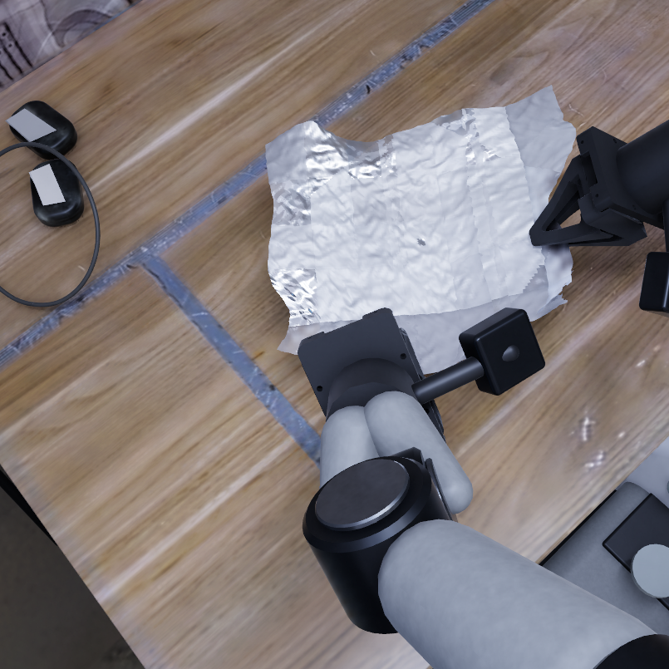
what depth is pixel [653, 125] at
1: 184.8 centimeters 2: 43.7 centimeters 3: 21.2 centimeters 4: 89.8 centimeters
4
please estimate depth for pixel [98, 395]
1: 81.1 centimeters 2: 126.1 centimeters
1
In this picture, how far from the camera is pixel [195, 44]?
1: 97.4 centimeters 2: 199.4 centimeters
1
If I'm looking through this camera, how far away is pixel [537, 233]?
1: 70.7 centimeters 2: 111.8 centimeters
1
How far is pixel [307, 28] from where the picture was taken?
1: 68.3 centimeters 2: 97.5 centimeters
2
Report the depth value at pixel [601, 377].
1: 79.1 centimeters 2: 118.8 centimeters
1
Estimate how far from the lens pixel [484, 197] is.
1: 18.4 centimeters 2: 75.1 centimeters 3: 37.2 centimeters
2
